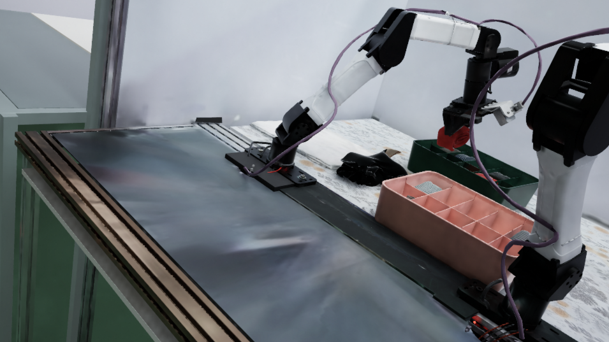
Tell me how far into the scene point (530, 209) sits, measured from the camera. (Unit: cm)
The estimated depth of point (530, 209) from the camera is 135.9 centimeters.

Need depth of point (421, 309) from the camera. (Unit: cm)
The camera sees point (421, 309) at a depth of 78.6 centimeters.

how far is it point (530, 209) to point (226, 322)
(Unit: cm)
Taking depth into account, point (530, 209) and point (226, 322) are 103.2 centimeters apart.

